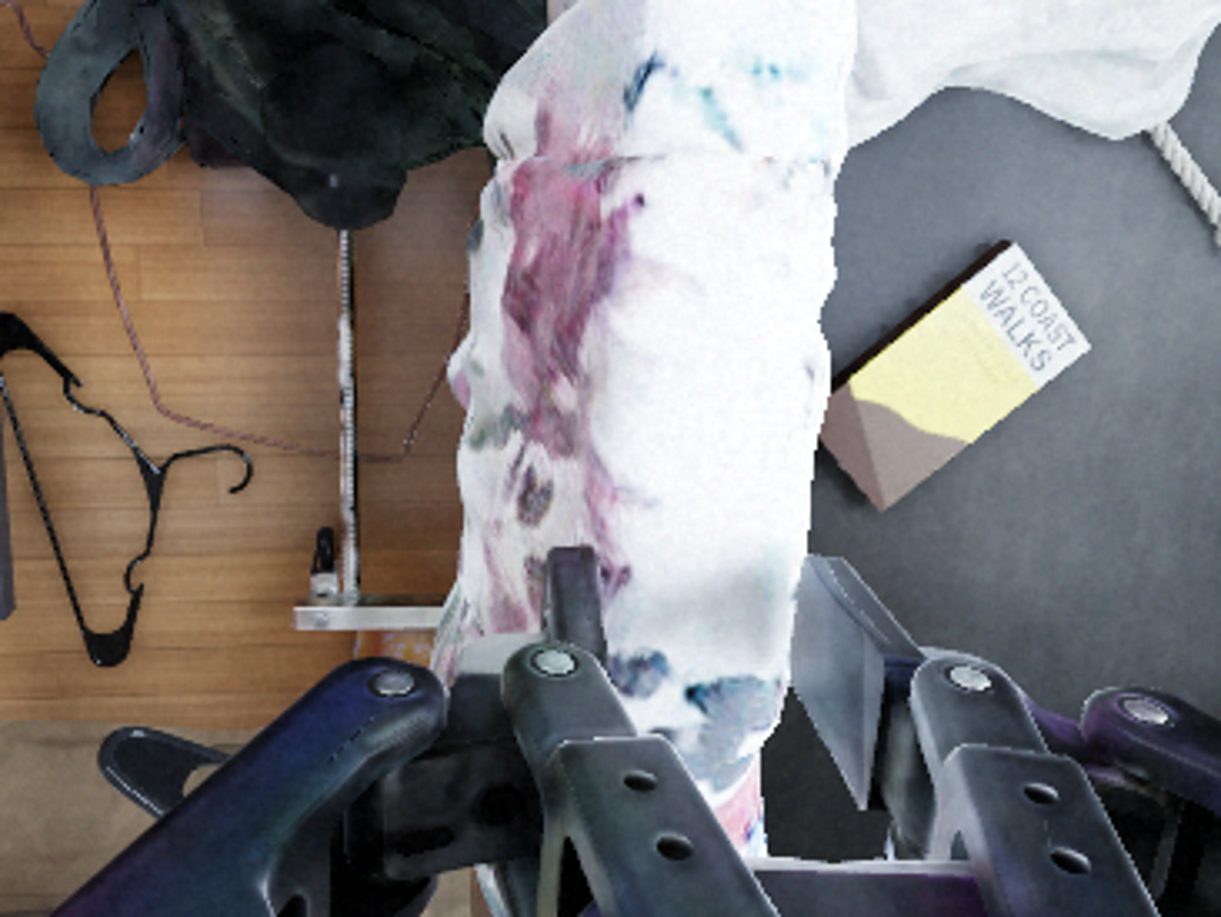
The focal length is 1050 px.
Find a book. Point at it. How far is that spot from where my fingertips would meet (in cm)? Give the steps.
Where the fingertips would meet: at (690, 605), depth ≈ 17.1 cm
Book: at (949, 355), depth ≈ 67.8 cm
Forward = object depth - fingertip depth = 67.8 - 17.1 = 50.7 cm
Right of the fingertips ≈ 23.0 cm
Down from the fingertips ≈ -5.9 cm
Total distance = √(forward² + right² + down²) = √(50.7² + 23.0² + (-5.9)²) = 56.0 cm
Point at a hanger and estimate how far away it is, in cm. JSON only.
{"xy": [15, 328], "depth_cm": 107.4}
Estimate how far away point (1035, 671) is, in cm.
77.4
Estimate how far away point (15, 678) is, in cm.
118.0
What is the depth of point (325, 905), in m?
0.100
